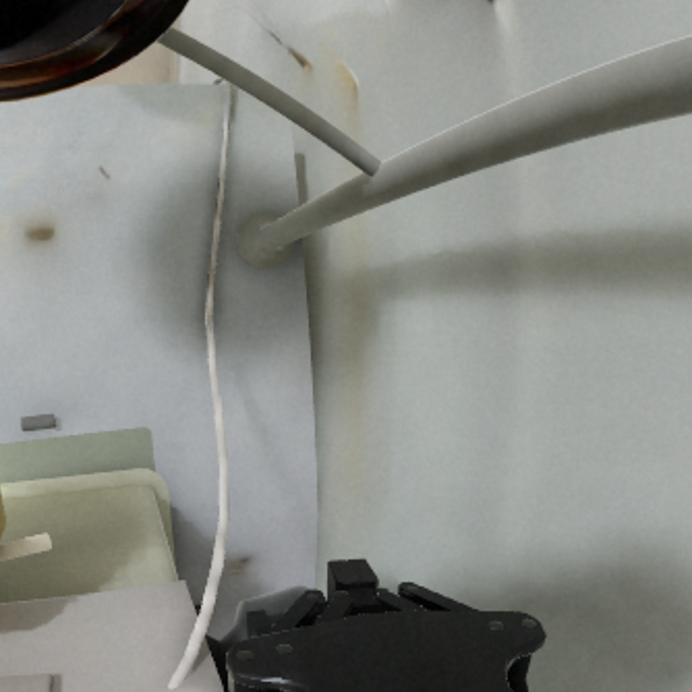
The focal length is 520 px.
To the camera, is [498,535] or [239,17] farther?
[239,17]

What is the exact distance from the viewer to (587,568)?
0.157 meters

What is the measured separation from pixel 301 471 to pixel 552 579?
0.741 ft

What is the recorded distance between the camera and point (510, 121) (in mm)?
130

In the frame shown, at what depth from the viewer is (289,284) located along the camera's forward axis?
0.357 meters

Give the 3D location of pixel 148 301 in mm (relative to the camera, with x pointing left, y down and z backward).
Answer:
(124, -31, -316)

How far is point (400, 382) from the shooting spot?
27.6 centimetres

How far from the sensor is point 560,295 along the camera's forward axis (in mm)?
178

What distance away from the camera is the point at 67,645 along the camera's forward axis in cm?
13.6

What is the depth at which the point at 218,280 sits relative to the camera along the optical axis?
336 mm

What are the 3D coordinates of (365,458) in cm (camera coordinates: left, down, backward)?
(-1.3, 6.7, -31.0)

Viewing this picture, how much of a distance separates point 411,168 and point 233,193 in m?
0.194

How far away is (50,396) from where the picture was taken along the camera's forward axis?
0.948ft

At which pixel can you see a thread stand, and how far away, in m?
(593,96), 0.104 m

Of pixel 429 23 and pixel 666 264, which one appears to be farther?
pixel 429 23

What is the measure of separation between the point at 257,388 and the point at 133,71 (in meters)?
1.039

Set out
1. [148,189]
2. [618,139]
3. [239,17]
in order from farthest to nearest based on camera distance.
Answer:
[239,17], [148,189], [618,139]

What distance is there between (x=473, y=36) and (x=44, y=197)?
0.854 feet
